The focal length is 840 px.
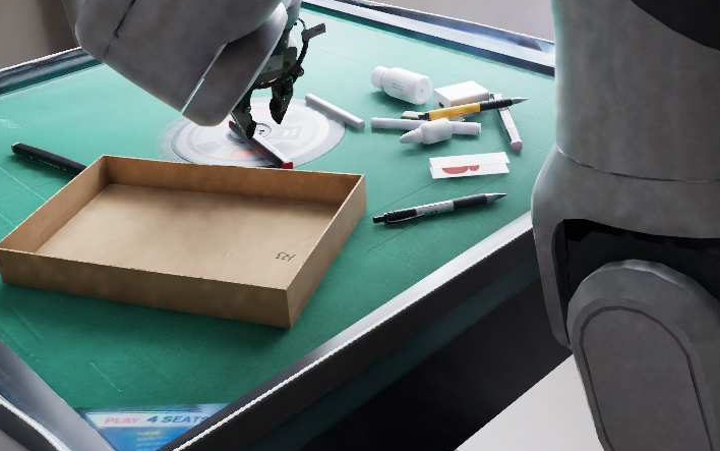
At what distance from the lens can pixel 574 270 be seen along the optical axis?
663 millimetres

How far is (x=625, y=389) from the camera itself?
0.629 m

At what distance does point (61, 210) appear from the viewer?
906mm

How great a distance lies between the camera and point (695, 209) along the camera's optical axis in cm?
54.6

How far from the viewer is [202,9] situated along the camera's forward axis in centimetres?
48.3

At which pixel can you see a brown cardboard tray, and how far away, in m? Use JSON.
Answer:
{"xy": [284, 239], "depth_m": 0.862}

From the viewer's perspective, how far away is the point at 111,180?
991 millimetres

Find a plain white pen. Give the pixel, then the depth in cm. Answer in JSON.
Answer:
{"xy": [356, 123], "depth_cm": 108.6}

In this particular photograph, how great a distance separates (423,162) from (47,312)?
1.482 feet

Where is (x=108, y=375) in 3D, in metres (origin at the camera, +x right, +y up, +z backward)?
(-0.208, -0.123, -0.700)

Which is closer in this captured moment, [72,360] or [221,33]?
[221,33]

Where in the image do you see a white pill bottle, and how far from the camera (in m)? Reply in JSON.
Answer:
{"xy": [397, 85], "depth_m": 1.146}

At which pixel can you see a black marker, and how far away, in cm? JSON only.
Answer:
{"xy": [46, 157], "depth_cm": 103.8}

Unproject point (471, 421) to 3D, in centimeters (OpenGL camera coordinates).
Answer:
(11.4, -20.1, -86.4)

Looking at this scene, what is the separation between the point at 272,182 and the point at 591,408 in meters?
0.429

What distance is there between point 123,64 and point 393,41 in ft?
2.952

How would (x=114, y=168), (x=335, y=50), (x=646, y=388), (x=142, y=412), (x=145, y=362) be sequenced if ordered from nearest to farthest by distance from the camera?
(x=646, y=388)
(x=142, y=412)
(x=145, y=362)
(x=114, y=168)
(x=335, y=50)

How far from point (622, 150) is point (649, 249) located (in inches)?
3.37

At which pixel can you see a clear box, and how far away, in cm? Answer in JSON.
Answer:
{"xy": [450, 163], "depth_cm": 96.5}

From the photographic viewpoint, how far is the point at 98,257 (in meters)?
0.854

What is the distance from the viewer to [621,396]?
0.635 meters

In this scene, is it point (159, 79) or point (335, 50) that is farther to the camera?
point (335, 50)
